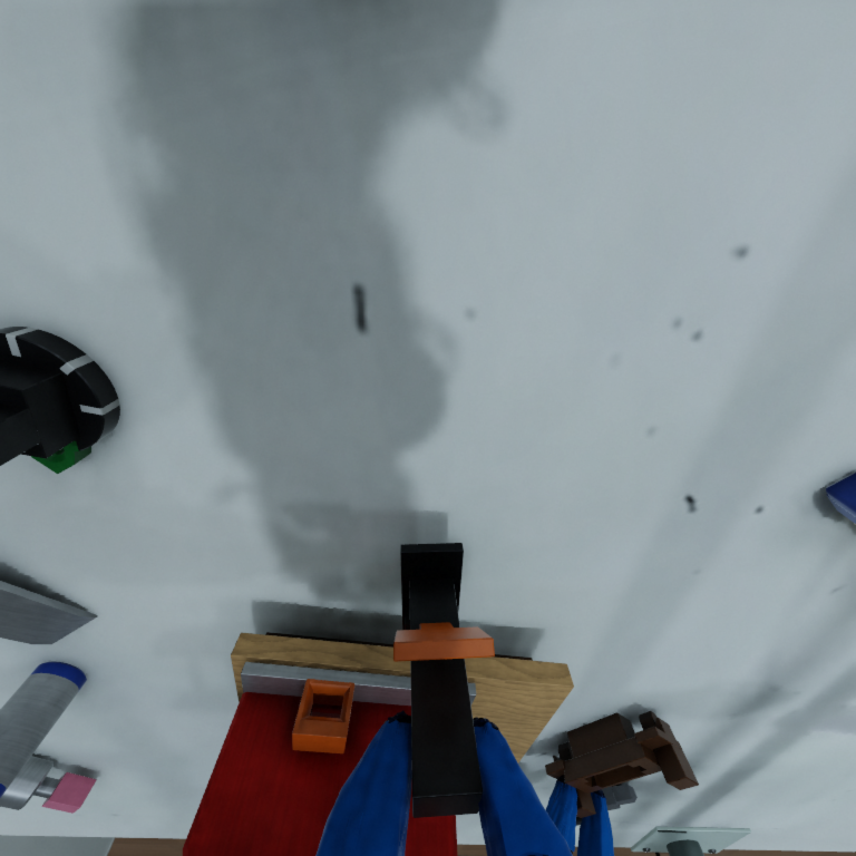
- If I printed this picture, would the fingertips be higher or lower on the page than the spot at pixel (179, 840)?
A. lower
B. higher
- B. higher
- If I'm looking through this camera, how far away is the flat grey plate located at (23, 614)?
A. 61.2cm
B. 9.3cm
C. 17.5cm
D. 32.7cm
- C. 17.5cm
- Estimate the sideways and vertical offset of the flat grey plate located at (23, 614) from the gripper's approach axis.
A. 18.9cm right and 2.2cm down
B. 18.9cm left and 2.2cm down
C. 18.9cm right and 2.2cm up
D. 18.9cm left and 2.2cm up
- B. 18.9cm left and 2.2cm down
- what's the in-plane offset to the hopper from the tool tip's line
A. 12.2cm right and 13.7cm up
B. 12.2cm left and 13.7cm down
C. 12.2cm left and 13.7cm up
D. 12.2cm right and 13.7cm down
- D. 12.2cm right and 13.7cm down
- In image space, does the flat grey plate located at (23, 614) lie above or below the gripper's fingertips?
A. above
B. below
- A. above
